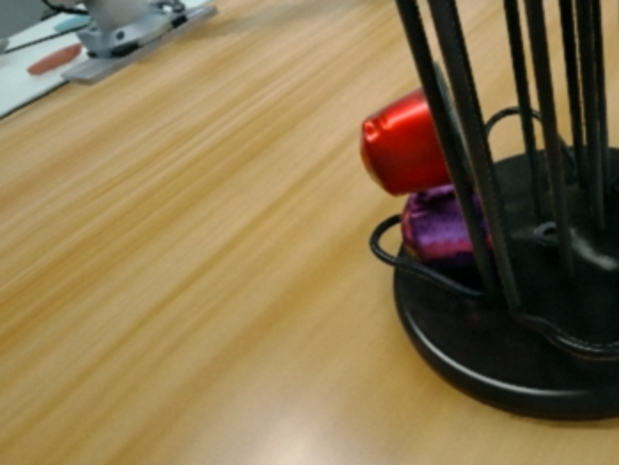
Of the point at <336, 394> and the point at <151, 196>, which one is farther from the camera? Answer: Farther: the point at <151, 196>
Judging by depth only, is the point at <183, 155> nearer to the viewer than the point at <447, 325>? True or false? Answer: False
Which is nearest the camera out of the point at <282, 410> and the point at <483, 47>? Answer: The point at <282, 410>, I think.
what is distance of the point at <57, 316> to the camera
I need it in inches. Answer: Somewhere near 10.2 inches.
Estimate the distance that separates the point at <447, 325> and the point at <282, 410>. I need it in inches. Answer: roughly 2.3 inches
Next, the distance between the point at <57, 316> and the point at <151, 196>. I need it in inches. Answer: Just about 3.5 inches.
